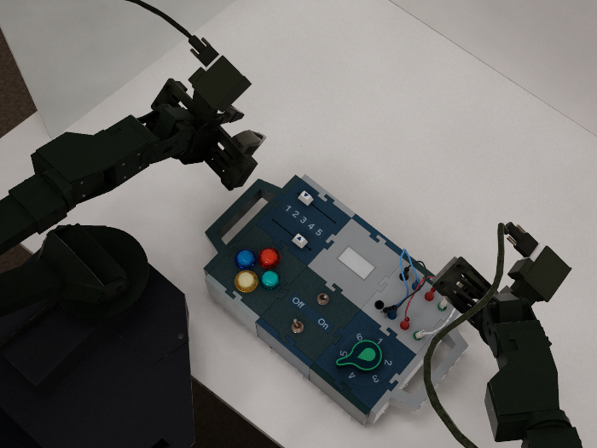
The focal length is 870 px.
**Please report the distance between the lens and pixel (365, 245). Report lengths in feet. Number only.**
4.1

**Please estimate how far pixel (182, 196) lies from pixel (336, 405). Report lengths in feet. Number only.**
1.3

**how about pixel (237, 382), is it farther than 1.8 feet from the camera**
Yes.

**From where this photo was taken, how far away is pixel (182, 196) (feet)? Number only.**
4.5

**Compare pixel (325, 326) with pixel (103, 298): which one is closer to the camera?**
pixel (103, 298)

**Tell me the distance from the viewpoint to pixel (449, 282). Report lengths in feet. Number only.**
3.1

